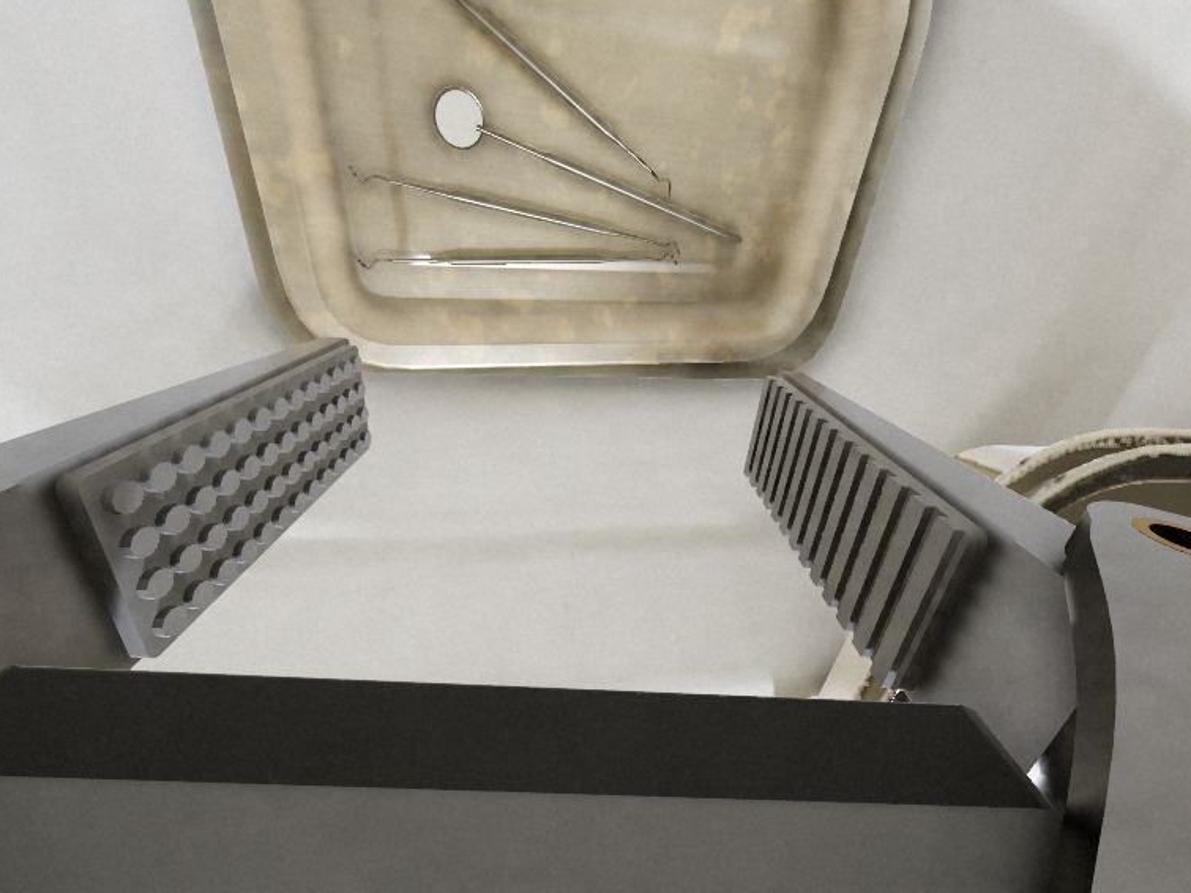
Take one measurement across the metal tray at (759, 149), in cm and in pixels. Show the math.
True size ≈ 25.9 cm
Edges: (255, 176), (860, 176)
Apparent size = 860 − 255 = 605 px
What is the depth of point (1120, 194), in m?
0.195
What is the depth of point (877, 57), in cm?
20.3
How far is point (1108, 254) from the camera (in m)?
0.202
